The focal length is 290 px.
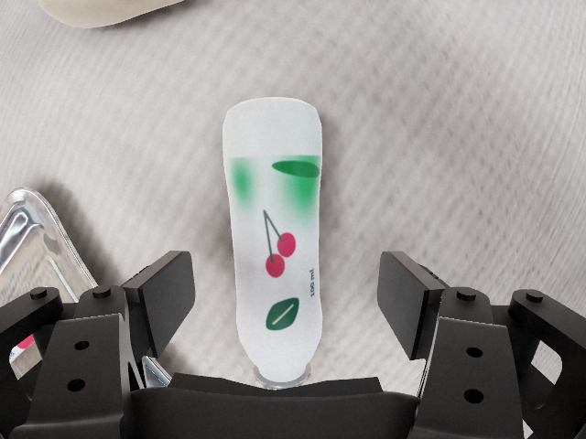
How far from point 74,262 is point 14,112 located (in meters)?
0.11

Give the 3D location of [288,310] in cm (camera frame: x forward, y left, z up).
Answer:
(9.8, 0.1, -3.2)

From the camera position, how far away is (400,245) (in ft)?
0.43

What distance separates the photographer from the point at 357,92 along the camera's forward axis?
0.12 m

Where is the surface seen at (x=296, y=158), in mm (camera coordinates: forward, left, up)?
(88, -1, 19)

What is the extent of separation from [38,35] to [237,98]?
0.495 feet

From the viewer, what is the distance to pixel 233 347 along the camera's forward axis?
5.48 inches

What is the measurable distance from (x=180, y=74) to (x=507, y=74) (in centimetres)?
17.2

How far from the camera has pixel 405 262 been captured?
0.280 ft

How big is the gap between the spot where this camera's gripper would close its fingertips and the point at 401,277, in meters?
0.04

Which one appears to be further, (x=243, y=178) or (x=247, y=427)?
(x=243, y=178)

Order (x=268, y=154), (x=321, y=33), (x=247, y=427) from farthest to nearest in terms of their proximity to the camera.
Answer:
(x=321, y=33)
(x=268, y=154)
(x=247, y=427)

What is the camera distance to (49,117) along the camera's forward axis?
0.379ft

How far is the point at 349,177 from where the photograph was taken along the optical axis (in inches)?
4.88

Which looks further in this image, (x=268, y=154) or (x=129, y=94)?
(x=129, y=94)

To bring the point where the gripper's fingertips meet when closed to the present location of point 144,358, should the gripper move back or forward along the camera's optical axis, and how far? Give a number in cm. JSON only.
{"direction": "forward", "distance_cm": 1.8}

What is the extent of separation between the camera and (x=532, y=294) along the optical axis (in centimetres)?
5.0

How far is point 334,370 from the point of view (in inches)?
5.63

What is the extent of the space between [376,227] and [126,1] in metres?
0.15

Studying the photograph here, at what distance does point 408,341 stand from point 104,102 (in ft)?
0.54

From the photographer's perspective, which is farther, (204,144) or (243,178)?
(204,144)

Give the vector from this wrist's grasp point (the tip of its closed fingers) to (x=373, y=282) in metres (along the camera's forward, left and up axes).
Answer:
(0.029, -0.041, -0.009)

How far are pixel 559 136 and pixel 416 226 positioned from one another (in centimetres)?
12.1

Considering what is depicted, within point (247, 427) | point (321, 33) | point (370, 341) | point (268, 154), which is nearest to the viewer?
point (247, 427)

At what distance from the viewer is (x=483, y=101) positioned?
0.386 feet

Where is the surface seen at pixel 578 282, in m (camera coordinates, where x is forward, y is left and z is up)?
(0.136, -0.214, -0.047)

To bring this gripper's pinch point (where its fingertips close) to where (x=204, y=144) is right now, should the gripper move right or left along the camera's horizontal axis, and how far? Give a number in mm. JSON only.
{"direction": "left", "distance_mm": 37}
